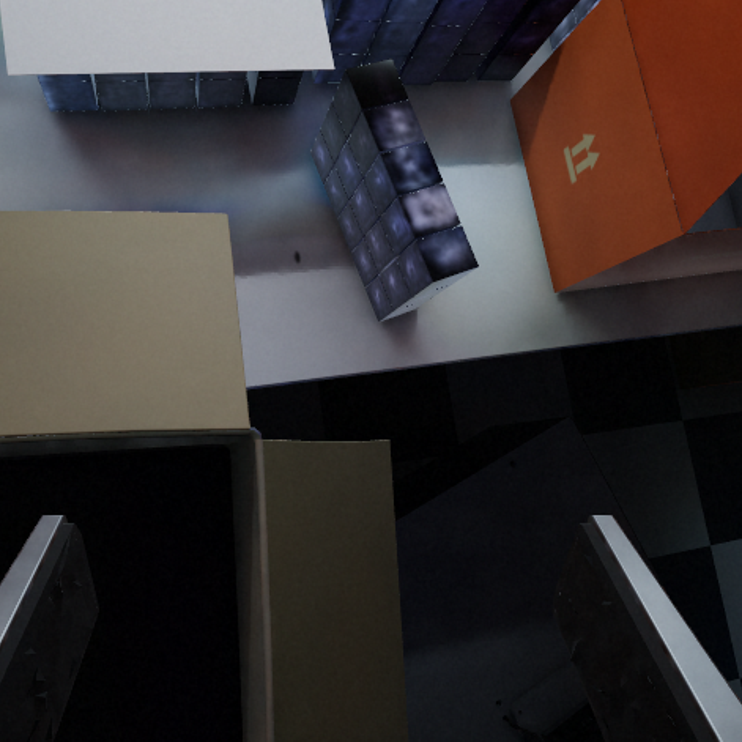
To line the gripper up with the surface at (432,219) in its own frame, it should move 9.5 centimeters right and 5.1 centimeters down.
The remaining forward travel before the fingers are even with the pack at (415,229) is 37.7 centimeters.
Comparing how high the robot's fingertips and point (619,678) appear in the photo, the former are higher.
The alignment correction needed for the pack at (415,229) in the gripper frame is 8.0 centimeters right and 5.6 centimeters down.
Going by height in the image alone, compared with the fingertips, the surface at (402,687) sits lower.
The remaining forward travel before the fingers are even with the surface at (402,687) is 17.9 centimeters.
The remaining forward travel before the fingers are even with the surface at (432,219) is 38.6 centimeters.
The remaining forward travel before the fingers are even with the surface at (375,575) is 20.9 centimeters.
